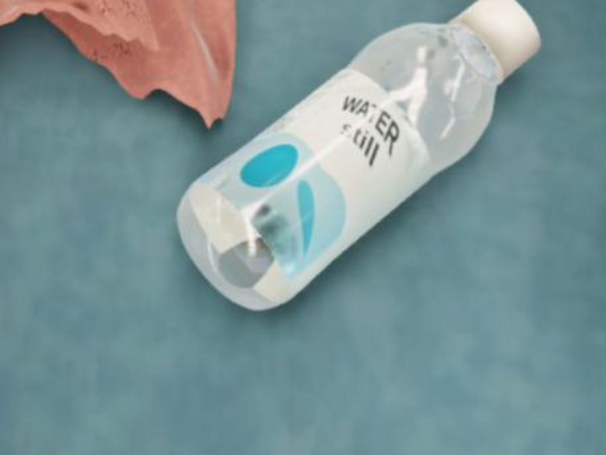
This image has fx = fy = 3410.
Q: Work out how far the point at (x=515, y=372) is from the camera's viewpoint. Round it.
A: The depth is 1.3 m.
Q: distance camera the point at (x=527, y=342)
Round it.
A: Its depth is about 1.3 m.
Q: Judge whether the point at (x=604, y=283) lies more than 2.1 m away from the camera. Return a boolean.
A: False
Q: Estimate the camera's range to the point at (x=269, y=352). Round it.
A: Around 1.3 m.
